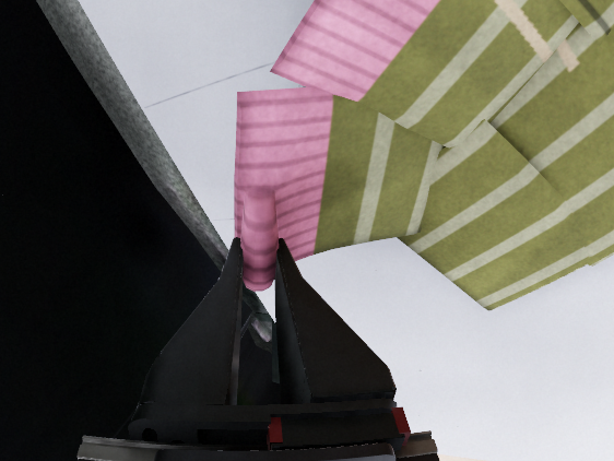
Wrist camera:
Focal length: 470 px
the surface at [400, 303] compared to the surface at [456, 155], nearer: The surface at [456, 155]
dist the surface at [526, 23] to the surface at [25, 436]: 112.4 centimeters
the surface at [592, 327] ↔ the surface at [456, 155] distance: 14.5 centimeters
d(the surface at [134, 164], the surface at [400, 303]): 103.8 centimeters
